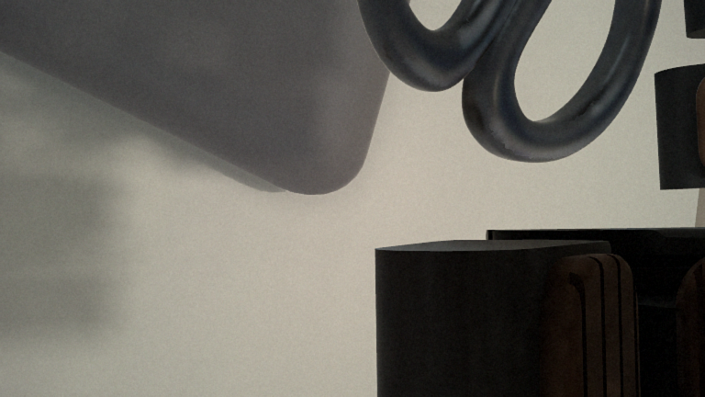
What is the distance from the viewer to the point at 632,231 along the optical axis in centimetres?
6.7

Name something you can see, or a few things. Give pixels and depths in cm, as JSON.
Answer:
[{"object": "scissors", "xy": [486, 71], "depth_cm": 10.3}]

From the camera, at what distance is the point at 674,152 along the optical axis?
0.116m

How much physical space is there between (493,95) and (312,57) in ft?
0.502

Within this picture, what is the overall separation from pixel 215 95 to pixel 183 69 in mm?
13

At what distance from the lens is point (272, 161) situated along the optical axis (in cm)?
25.6

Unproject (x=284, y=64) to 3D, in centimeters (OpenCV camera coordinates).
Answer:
(-2.3, -4.5, 24.4)

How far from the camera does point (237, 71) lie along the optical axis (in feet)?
0.775

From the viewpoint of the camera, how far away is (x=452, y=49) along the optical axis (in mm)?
99

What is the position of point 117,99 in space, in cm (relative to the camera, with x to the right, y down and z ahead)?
(-7.6, -3.2, 23.5)

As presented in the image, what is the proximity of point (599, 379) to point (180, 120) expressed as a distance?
208 millimetres

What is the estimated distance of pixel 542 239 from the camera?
68mm

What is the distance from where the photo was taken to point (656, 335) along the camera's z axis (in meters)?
0.066

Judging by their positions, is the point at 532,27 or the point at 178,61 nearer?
the point at 532,27

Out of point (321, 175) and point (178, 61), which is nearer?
point (178, 61)

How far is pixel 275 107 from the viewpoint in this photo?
245 mm

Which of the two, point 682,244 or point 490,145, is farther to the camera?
point 490,145

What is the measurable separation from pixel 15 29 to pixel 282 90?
8.3 cm
